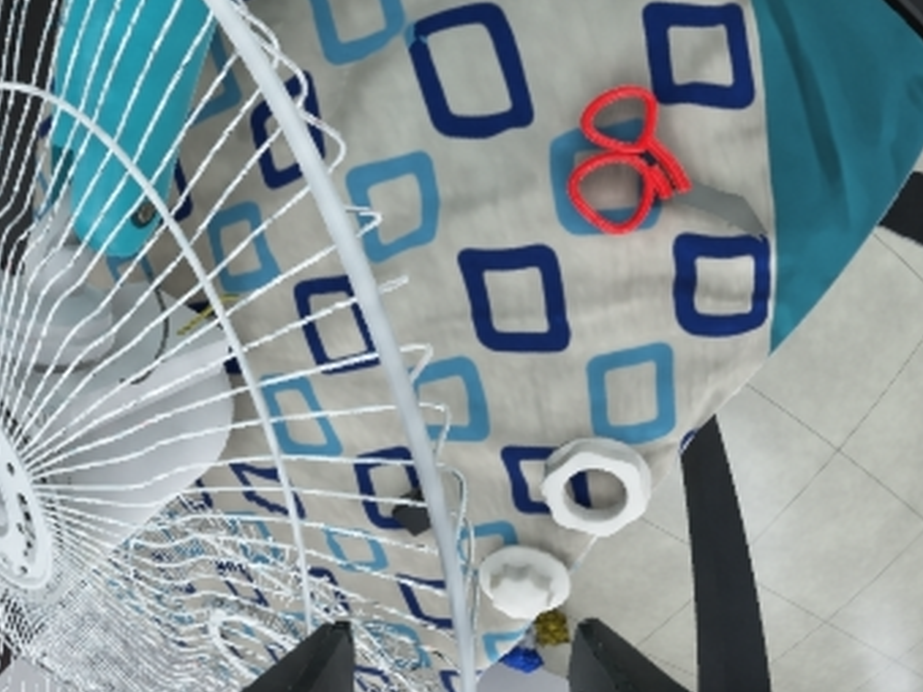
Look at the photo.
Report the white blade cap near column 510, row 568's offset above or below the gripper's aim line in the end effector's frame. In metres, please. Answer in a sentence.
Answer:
In the gripper frame, the vertical correction needed to align with the white blade cap near column 510, row 568 is 0.116 metres down.
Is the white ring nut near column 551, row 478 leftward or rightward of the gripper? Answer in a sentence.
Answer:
In the photo, the white ring nut near column 551, row 478 is found to the right of the gripper.
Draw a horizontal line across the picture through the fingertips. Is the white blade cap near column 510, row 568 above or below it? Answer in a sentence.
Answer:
The white blade cap near column 510, row 568 appears above the fingertips in the picture.
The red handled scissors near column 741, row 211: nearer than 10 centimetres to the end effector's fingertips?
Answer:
No.
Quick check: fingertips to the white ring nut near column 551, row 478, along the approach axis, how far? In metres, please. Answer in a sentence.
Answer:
The forward distance from the fingertips along the tool axis to the white ring nut near column 551, row 478 is 0.159 metres.
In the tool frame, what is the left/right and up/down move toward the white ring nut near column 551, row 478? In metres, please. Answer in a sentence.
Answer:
The in-plane displacement from the gripper axis to the white ring nut near column 551, row 478 amounts to 0.044 metres right and 0.047 metres down.
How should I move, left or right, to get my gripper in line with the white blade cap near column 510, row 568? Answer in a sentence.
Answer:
To line up with the white blade cap near column 510, row 568, the gripper must shift right.
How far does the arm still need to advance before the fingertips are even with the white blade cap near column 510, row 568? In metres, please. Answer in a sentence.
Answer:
The gripper's remaining advance to be level with the white blade cap near column 510, row 568 is 0.178 metres.
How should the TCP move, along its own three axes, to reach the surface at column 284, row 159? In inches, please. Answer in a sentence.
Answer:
Measured from the fingertips in the end effector's frame, the surface at column 284, row 159 lies 3.3 inches left, 4.2 inches up and 7.1 inches forward.
